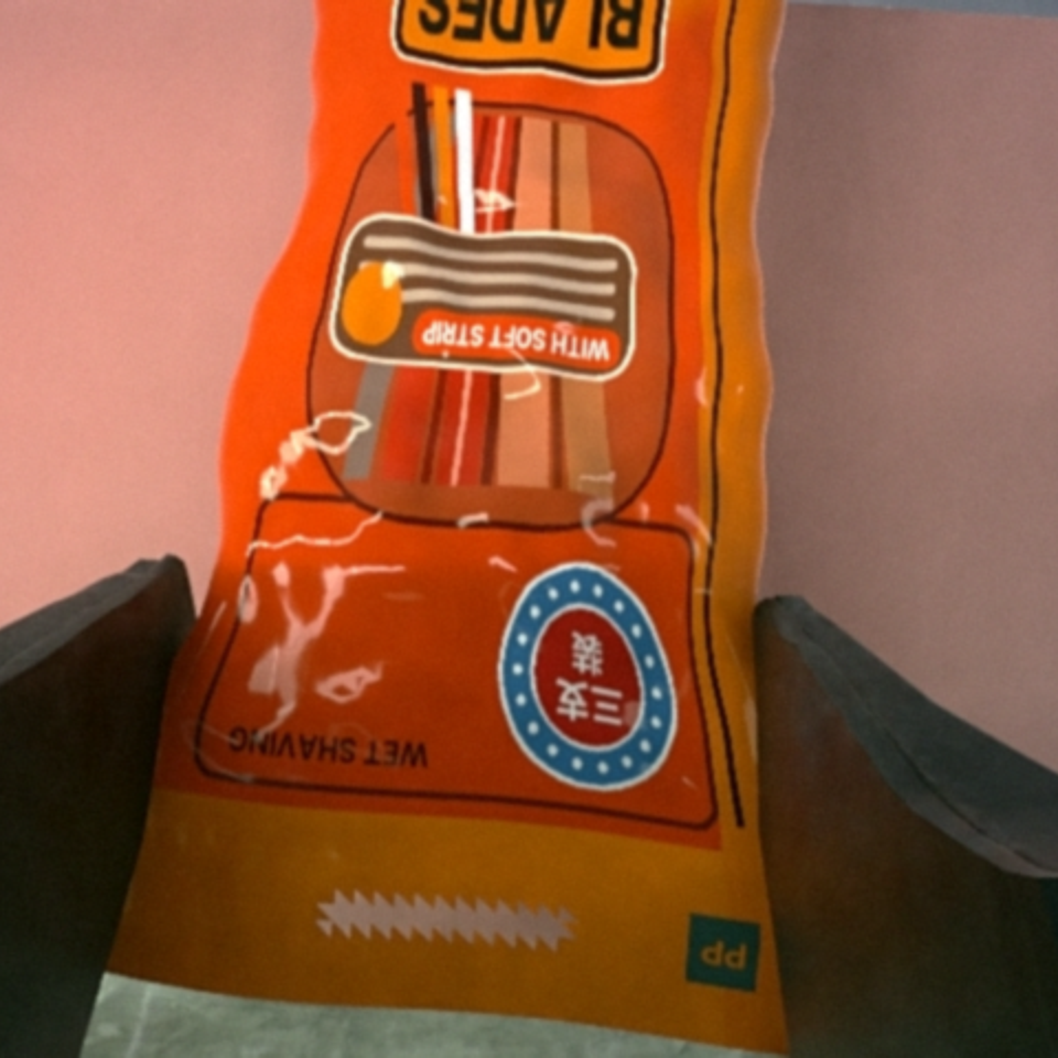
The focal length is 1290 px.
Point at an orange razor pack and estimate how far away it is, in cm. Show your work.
Pixel: (424, 578)
Endpoints: (220, 527), (767, 527)
Size in pixels = 767 - 220 = 547 px
Physical size ~ 6.1 cm
Distance from the camera = focal length * physical size / size in pixels = 1290 * 6.1 / 547 = 14.4 cm
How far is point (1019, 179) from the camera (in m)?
0.236
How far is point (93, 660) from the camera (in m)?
0.120
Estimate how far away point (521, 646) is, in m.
0.140
